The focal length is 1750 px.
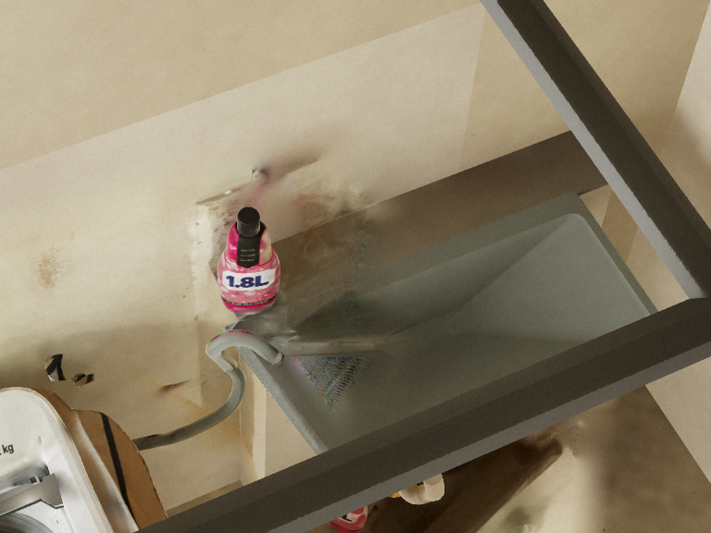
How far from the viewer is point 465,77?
3.349 metres

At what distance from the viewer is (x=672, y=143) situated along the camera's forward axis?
3.904m

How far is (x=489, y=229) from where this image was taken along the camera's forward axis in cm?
354.2

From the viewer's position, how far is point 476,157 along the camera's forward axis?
3.604 metres

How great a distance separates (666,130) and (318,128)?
0.995 meters

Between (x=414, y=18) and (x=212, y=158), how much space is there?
0.442 m

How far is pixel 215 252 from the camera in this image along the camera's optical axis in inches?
134.85

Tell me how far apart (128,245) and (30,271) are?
0.193 m

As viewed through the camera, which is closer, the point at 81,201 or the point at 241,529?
the point at 241,529

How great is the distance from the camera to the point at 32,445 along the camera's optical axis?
128.03 inches

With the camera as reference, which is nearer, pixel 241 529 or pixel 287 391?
pixel 241 529

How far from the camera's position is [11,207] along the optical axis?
301.3cm

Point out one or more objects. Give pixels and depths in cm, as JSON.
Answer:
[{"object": "grey hose", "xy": [195, 427], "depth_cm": 350.8}, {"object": "pink bottle", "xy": [238, 262], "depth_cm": 325.3}]

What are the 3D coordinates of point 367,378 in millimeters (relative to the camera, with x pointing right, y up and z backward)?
(23, -220, -3451)

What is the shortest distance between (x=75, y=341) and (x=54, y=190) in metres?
0.503

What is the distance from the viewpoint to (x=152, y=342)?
358.4 cm

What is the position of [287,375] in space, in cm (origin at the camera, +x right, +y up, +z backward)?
(-13.0, -20.8, -335.7)

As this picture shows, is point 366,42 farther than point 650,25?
No
